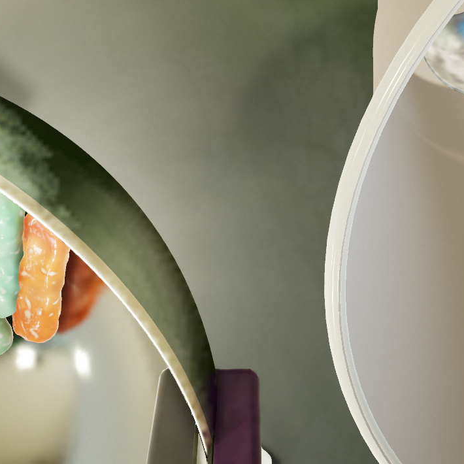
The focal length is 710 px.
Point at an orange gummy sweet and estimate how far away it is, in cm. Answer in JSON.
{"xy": [38, 318], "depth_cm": 15.3}
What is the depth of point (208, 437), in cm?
9.3
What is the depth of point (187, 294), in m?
0.105
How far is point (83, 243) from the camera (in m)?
0.083
